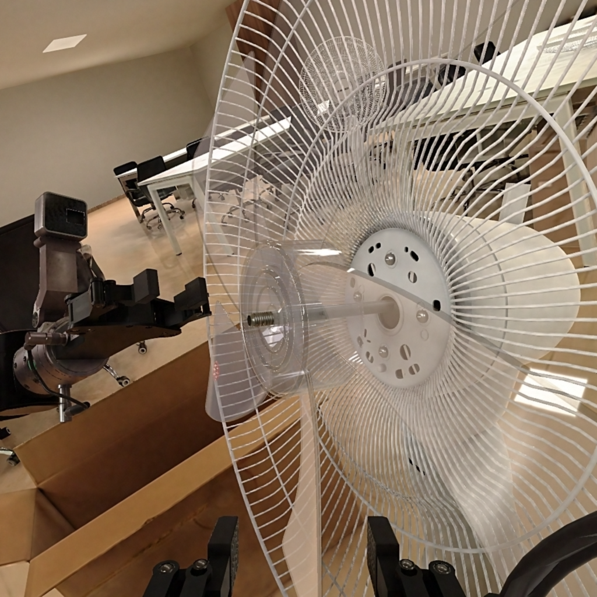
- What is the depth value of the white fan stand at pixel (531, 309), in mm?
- 245 mm.
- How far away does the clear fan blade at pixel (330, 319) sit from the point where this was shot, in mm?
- 199 mm.
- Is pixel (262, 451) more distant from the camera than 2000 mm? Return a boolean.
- False
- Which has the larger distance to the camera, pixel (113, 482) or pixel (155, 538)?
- Pixel (113, 482).
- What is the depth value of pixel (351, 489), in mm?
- 309 mm.
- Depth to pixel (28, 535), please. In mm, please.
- 784 mm.
